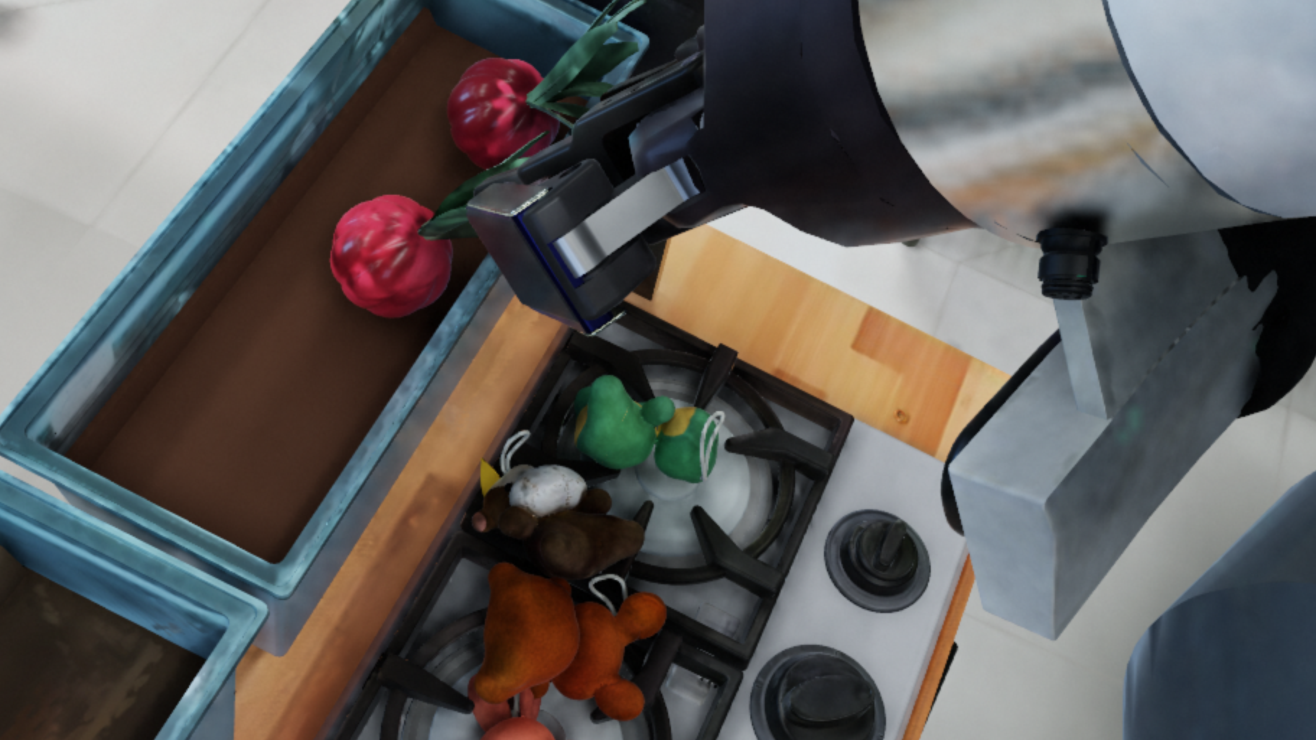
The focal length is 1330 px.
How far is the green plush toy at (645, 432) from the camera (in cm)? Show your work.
True size ≈ 6.8 cm
Edge pixels: (574, 409), (717, 456)
Size in the image = √((717 − 574)² + (456 − 409)²) = 151 px
Distance = focal length × true size / size in the image = 1330 × 6.8 / 151 = 59.9 cm
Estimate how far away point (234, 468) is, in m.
0.435
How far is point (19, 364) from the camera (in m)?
1.190
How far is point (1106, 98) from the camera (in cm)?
18.3
